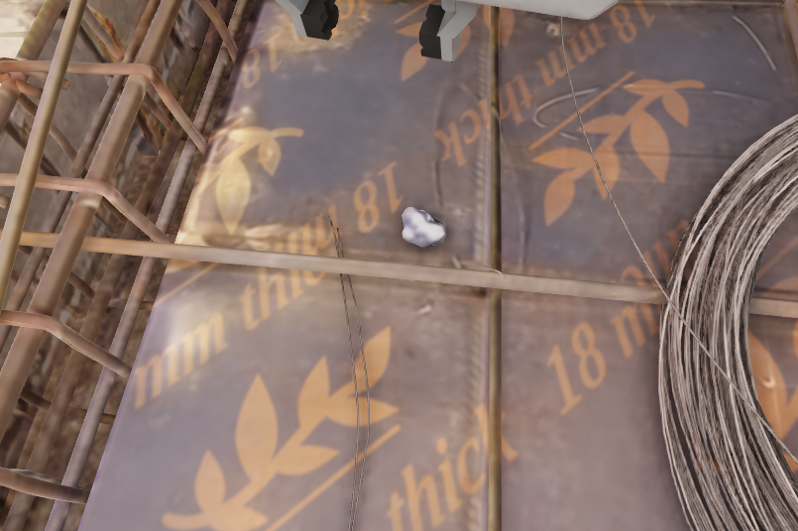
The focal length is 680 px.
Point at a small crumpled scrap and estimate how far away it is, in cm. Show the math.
Location: (412, 233)
Endpoints: (402, 219), (444, 240)
Size in the image = sqrt((444 - 402)^2 + (240 - 219)^2) = 47 px
Actual size: about 3.5 cm
Depth = focal length * actual size / size in the image = 680 * 3.5 / 47 = 50.6 cm
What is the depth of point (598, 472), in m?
0.422
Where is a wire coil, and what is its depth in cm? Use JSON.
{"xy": [757, 457], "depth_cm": 39.0}
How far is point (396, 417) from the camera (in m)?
0.446
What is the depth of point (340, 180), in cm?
54.0
